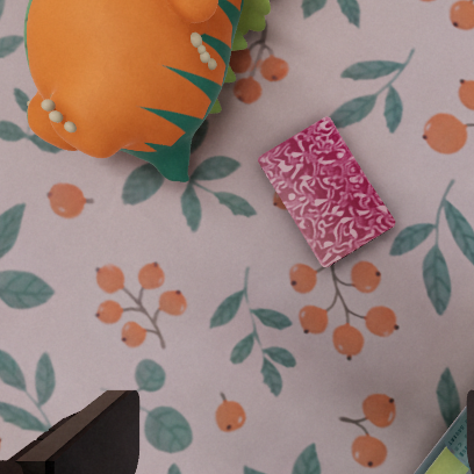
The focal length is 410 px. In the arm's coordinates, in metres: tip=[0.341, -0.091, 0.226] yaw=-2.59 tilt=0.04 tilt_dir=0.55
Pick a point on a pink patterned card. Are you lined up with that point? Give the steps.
Pink patterned card: pixel (317, 189)
Where the gripper would land: (310, 311)
Gap right in the picture ~ 0.006 m
Gap up in the picture ~ 0.084 m
Picture right, in the arm's axes = (cos(yaw), sin(yaw)) = (cos(-2.59), sin(-2.59)) = (-0.852, -0.524)
Picture up, in the arm's axes = (-sin(yaw), cos(yaw)) = (0.524, -0.852)
Move = gap right * picture right + gap up * picture up = 0.006 * (-0.852, -0.524) + 0.084 * (0.524, -0.852) = (0.039, -0.075) m
New position = tip + move = (0.341, -0.091) + (0.039, -0.075) = (0.380, -0.166) m
Distance to move = sqrt(0.039**2 + (-0.075)**2) = 0.085 m
Lined up (within 0.02 m)? 0.085 >= 0.02, so no
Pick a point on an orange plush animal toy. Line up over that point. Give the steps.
Orange plush animal toy: pixel (100, 7)
Where the gripper would land: (310, 311)
Gap right in the picture ~ -0.093 m
Gap up in the picture ~ 0.156 m
Picture right, in the arm's axes = (cos(yaw), sin(yaw)) = (cos(-2.59), sin(-2.59)) = (-0.852, -0.524)
Picture up, in the arm's axes = (-sin(yaw), cos(yaw)) = (0.524, -0.852)
Move = gap right * picture right + gap up * picture up = -0.093 * (-0.852, -0.524) + 0.156 * (0.524, -0.852) = (0.161, -0.084) m
New position = tip + move = (0.341, -0.091) + (0.161, -0.084) = (0.502, -0.175) m
Distance to move = sqrt(0.161**2 + (-0.084)**2) = 0.182 m
Lined up already (within 0.02 m)? 0.182 >= 0.02, so no
